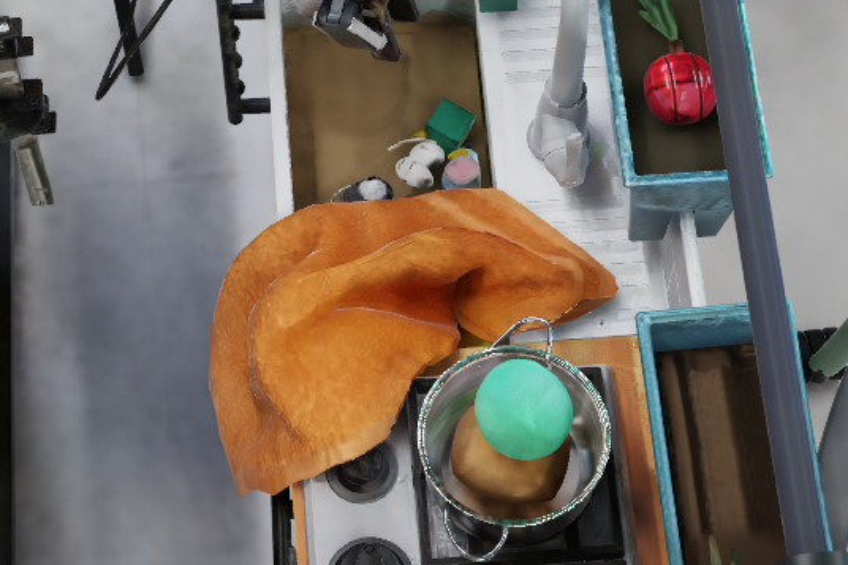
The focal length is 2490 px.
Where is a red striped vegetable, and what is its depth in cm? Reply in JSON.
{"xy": [665, 79], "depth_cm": 169.4}
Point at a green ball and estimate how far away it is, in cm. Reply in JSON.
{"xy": [524, 405], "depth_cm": 157.9}
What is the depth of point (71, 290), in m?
2.405
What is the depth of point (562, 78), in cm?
174.8
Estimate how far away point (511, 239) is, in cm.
180.8
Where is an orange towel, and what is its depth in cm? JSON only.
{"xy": [326, 273], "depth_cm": 175.3}
